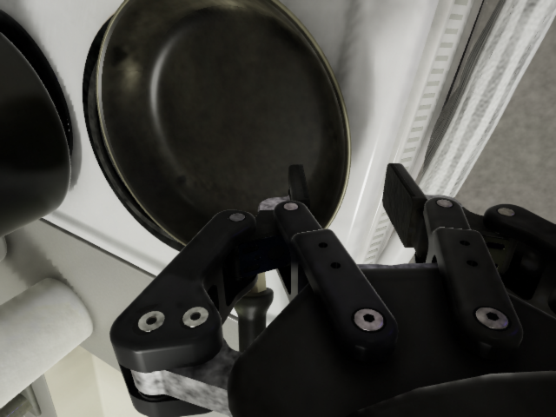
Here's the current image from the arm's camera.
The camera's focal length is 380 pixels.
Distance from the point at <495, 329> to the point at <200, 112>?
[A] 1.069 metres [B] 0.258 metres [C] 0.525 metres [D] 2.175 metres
[B] 0.258 metres
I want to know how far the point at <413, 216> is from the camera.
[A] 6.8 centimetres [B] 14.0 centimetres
[B] 14.0 centimetres
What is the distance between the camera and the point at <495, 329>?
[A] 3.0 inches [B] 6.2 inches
[A] 3.0 inches
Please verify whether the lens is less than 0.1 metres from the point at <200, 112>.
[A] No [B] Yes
[A] No
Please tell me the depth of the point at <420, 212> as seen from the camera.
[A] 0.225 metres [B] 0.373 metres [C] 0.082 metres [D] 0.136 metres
[D] 0.136 metres
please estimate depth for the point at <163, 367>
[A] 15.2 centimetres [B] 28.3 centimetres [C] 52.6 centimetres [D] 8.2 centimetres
[D] 8.2 centimetres
